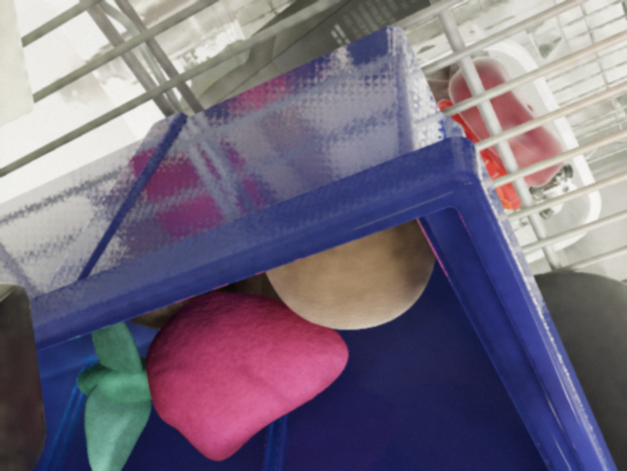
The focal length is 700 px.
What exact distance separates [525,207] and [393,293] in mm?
117

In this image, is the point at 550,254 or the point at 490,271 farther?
the point at 550,254

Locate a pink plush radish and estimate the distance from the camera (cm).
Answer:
(233, 382), 24.4 cm

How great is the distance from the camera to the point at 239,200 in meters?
0.183

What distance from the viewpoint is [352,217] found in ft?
0.452

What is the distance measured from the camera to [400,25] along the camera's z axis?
0.252 metres

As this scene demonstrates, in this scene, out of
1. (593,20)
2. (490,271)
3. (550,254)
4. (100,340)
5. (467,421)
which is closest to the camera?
(490,271)

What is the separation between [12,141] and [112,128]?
179mm

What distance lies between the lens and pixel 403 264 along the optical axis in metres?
0.194

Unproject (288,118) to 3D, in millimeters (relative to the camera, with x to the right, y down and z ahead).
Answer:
(-8, -36, 215)

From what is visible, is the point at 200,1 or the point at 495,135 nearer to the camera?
the point at 200,1

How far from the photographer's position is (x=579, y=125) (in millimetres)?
927

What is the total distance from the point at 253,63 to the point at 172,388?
607 millimetres

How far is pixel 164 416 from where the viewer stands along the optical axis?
25.3cm

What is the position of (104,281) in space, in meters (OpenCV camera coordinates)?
(-0.050, 0.011, 0.167)

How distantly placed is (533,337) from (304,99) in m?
0.108

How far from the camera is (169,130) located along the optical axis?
0.261m

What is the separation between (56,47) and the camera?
106.3cm
